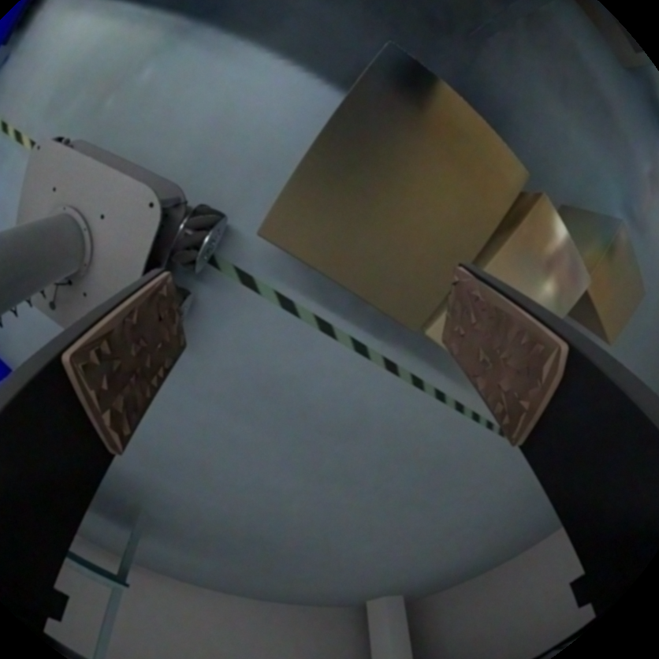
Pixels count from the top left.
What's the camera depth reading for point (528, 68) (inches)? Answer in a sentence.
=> Point (528, 68) appears at a camera distance of 22.1 inches.
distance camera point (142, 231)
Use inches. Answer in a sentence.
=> The scene depth at point (142, 231) is 19.9 inches.
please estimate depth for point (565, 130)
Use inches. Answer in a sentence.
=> In camera coordinates, point (565, 130) has a depth of 26.2 inches.
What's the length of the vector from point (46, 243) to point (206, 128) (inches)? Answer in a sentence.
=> The distance from point (46, 243) to point (206, 128) is 21.5 inches.
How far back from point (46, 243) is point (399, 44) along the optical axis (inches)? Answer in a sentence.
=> Measured from the camera, point (399, 44) sits behind point (46, 243) by 7.5 inches.
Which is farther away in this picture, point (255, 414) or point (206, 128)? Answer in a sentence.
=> Of point (255, 414) and point (206, 128), the one with the larger depth is point (255, 414).
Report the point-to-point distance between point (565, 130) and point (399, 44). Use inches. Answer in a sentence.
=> The real-world distance between point (565, 130) and point (399, 44) is approximately 28.0 inches.
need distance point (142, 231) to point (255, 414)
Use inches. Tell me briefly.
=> Straight-line distance, point (142, 231) to point (255, 414): 34.0 inches.
